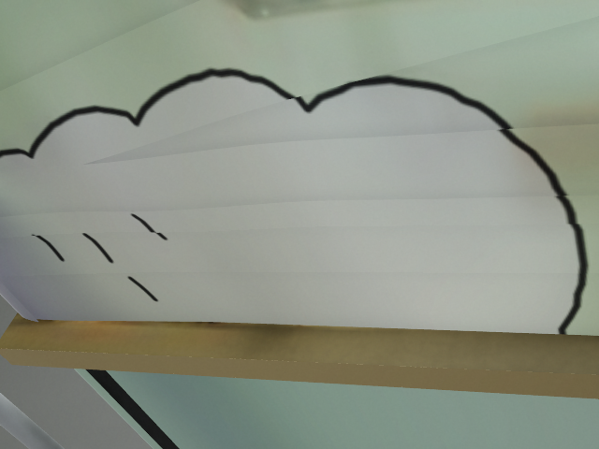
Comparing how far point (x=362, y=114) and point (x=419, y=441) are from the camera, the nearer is point (x=362, y=114).
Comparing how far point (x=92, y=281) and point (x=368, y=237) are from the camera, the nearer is point (x=368, y=237).
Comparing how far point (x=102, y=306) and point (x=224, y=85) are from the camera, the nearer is point (x=224, y=85).
